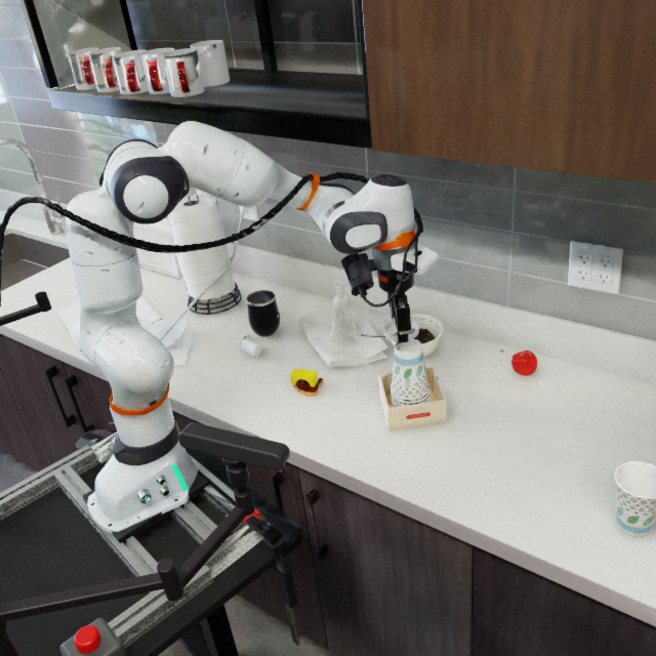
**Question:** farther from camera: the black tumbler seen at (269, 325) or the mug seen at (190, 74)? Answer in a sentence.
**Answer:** The farther one is the black tumbler.

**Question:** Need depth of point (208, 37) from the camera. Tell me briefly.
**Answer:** Around 1.87 meters.

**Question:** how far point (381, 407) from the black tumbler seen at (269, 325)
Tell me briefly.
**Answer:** Just about 0.44 meters.

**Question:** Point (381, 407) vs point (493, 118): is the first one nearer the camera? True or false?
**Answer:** False.

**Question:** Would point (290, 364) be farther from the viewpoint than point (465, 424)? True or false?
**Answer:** True.

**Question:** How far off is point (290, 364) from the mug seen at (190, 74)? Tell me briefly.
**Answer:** Somewhere around 0.75 meters.

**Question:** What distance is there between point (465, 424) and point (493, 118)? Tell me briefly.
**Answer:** Estimated: 0.68 meters.

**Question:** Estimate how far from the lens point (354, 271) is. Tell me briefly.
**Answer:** Close to 1.37 meters.

